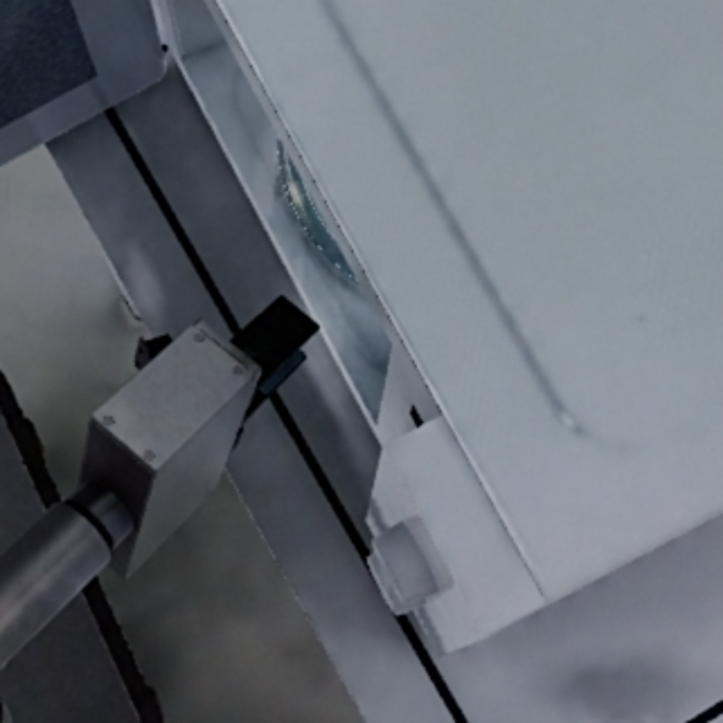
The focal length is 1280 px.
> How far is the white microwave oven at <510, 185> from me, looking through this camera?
about 23.7 inches
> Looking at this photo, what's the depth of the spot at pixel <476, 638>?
about 22.7 inches
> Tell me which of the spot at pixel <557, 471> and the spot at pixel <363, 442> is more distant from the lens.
the spot at pixel <363, 442>
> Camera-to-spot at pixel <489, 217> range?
about 23.5 inches
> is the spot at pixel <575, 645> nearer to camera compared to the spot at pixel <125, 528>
no
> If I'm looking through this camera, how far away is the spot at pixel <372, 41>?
about 24.4 inches
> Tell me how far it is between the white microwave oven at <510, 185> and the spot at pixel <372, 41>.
about 3.9 inches
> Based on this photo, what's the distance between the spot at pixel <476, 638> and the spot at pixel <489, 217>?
about 7.6 inches
